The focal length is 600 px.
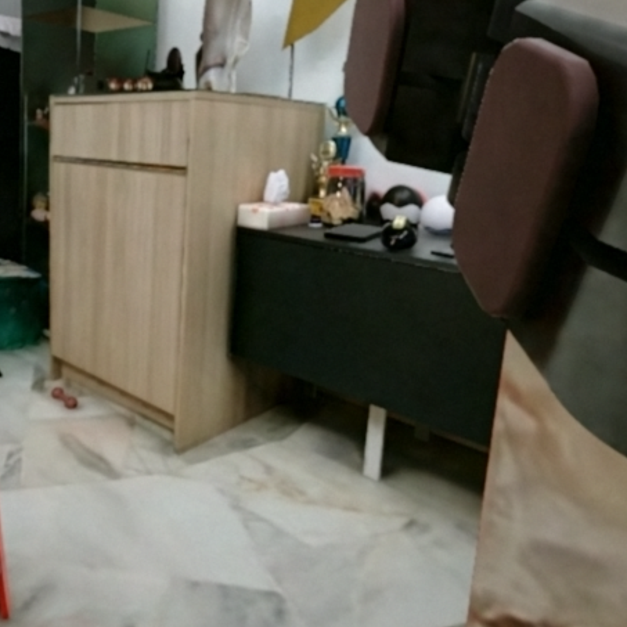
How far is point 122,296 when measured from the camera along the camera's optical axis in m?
1.567

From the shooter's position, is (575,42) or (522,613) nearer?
(575,42)

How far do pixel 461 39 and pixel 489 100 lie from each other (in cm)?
3.5

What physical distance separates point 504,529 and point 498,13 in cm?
57.9

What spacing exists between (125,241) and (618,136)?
1.574 metres

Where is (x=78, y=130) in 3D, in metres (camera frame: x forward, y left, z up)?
(1.550, 0.674, 0.525)

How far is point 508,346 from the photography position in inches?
23.05

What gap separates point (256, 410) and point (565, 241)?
1779 millimetres

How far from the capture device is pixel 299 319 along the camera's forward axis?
149.5 centimetres

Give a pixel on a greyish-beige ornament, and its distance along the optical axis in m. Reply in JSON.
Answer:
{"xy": [233, 25], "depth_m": 1.584}

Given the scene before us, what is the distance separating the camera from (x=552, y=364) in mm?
70

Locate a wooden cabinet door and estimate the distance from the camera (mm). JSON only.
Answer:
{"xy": [133, 341], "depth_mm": 1574}

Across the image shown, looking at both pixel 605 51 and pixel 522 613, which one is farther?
pixel 522 613

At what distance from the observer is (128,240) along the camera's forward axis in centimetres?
152.0

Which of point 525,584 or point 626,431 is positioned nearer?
point 626,431

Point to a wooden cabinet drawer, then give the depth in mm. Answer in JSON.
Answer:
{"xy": [126, 136], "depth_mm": 1460}

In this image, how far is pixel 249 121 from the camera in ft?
4.912

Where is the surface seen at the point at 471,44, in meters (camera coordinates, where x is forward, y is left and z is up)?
(0.105, -0.025, 0.047)

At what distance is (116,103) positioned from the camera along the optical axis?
1.449 metres

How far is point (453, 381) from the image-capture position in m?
1.334
